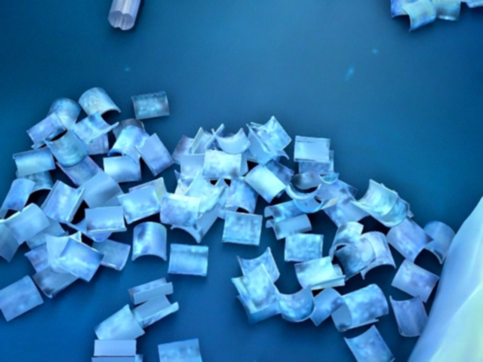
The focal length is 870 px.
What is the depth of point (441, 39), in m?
0.357
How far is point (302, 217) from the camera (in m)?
0.291
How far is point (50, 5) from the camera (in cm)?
35.8
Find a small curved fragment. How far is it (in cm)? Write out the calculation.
Location: (303, 181)
Endpoints: (294, 183), (338, 173)
Apparent size = sqrt((338 - 294)**2 + (183 - 173)**2) = 45 px
Physical size ~ 1.6 cm
Depth = focal length * physical size / apparent size = 870 * 1.6 / 45 = 30.9 cm
